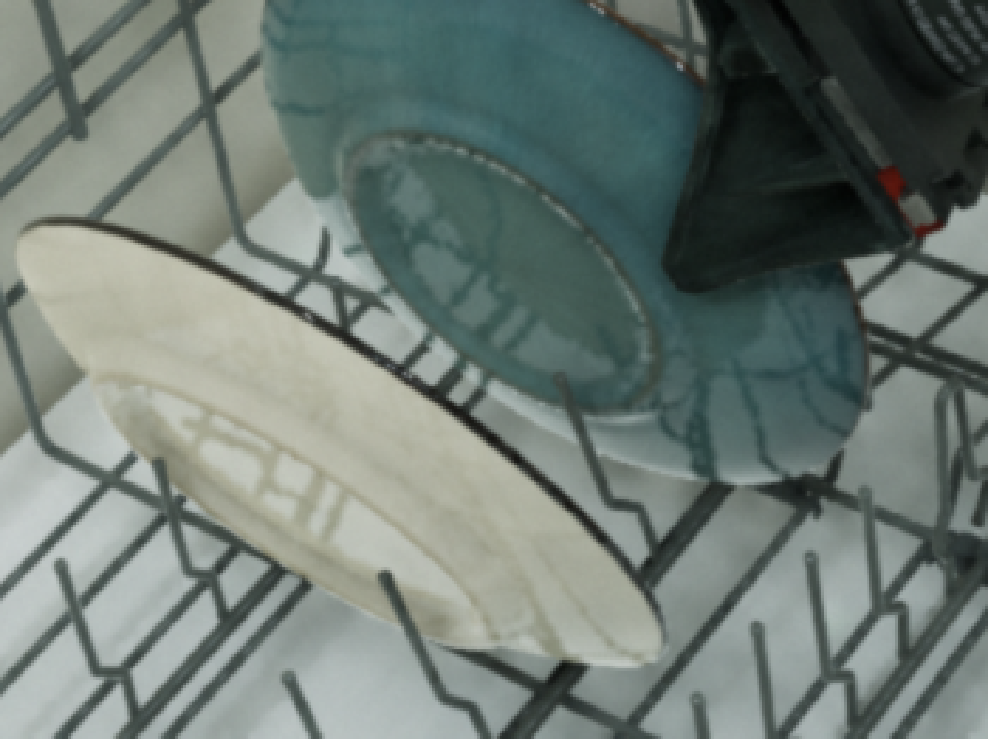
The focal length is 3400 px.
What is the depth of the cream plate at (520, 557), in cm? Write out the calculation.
True size ≈ 21.0 cm
Edges: (14, 247), (641, 665)
Apparent size = √((641 - 14)² + (665 - 247)²) = 754 px
Depth = focal length × true size / apparent size = 3400 × 21.0 / 754 = 94.7 cm
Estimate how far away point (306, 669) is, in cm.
108.0
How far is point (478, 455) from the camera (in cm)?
86.4
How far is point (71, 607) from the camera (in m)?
0.977
